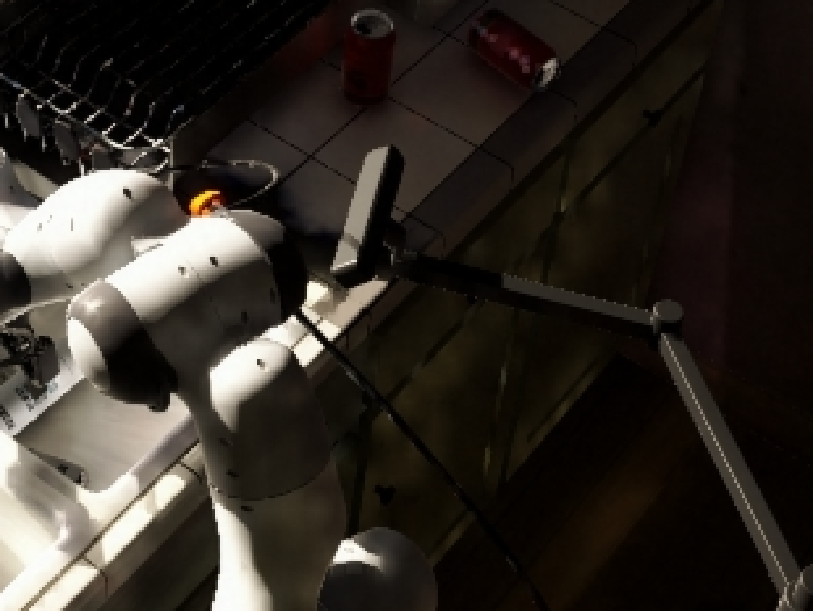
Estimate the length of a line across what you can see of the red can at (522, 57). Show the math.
True size ~ 13.0 cm
Edge pixels: (475, 21), (554, 81)
Size in pixels = sqrt((554 - 475)**2 + (81 - 21)**2) = 99 px
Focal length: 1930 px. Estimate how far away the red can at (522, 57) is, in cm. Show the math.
Distance = focal length * true size / size in pixels = 1930 * 13.0 / 99 = 253.4 cm
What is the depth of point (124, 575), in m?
2.01
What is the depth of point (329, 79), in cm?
254.9
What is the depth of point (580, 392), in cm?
321.0
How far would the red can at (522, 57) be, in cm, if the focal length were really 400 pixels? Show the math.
Distance = focal length * true size / size in pixels = 400 * 13.0 / 99 = 52.5 cm
